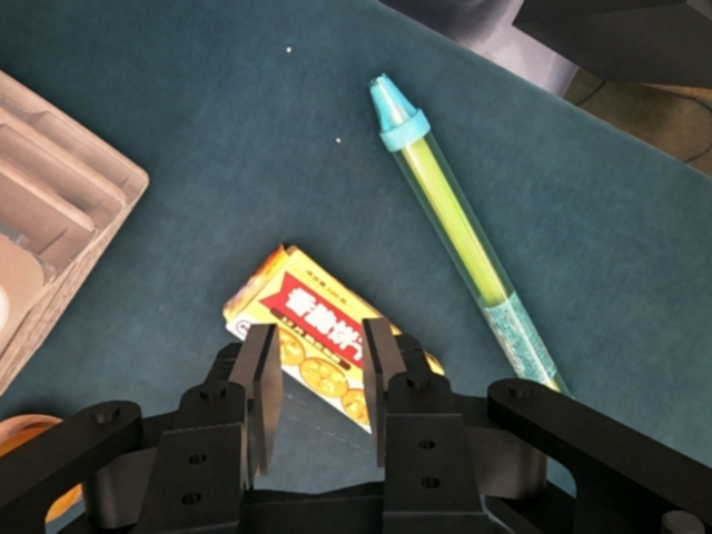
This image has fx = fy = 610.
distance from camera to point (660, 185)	0.451m
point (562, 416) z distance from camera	0.103m
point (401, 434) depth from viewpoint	0.090m
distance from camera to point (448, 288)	0.458m
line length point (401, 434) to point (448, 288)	0.373m
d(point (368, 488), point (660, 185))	0.437m
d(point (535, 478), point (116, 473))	0.075m
